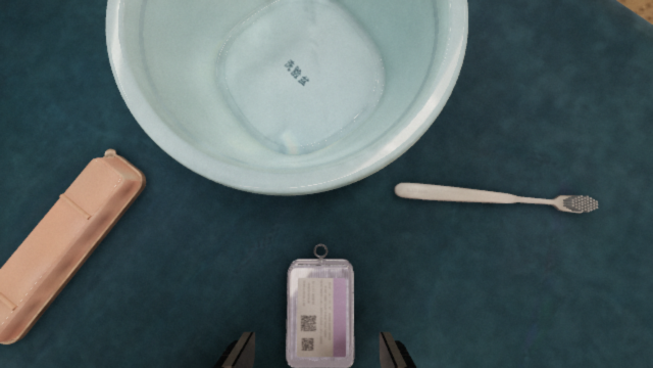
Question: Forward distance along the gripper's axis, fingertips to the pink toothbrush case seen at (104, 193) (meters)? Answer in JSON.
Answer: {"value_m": 0.039}

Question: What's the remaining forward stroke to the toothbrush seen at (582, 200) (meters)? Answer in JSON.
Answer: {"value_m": 0.046}

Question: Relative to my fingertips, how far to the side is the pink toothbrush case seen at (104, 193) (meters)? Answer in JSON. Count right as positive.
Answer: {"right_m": -0.197}

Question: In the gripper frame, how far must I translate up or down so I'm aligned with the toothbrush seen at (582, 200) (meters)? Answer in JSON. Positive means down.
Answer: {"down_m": -0.100}

